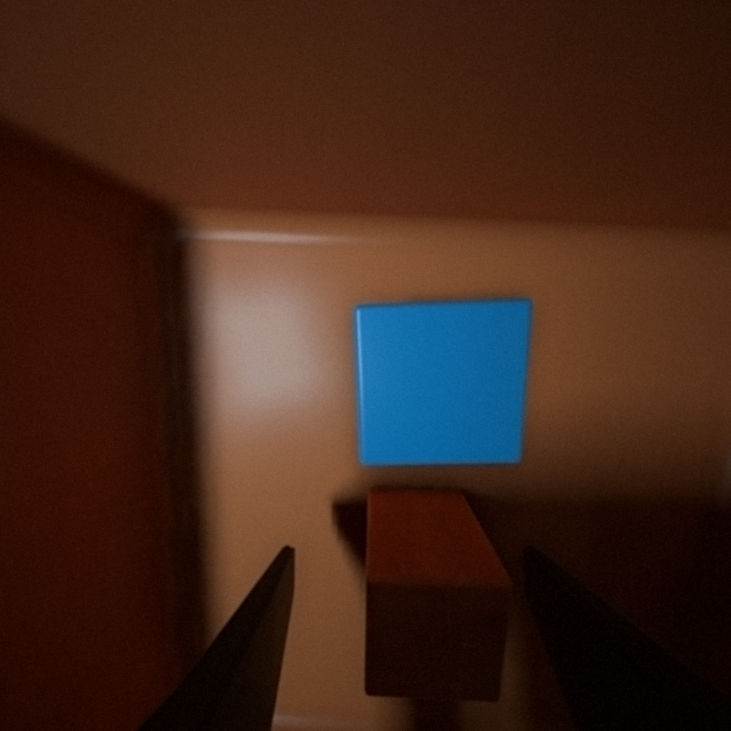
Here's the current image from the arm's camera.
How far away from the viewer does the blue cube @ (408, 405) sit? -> 4 centimetres.
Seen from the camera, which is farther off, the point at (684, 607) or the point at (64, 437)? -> The point at (684, 607).
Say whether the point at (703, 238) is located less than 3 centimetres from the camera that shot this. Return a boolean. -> False
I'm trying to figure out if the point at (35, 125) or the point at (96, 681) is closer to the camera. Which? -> The point at (35, 125).
